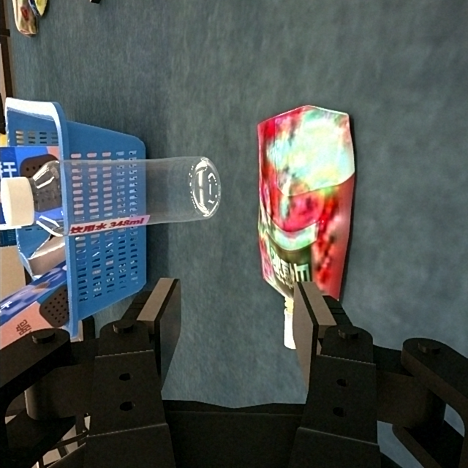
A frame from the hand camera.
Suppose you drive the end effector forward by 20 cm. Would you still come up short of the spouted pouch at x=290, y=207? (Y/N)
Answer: N
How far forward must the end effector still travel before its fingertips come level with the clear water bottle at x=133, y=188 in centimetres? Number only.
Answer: 19.5
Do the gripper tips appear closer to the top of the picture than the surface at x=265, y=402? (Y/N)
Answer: Y
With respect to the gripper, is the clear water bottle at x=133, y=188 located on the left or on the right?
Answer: left
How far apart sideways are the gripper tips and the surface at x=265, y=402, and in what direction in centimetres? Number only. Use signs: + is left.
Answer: -2.3
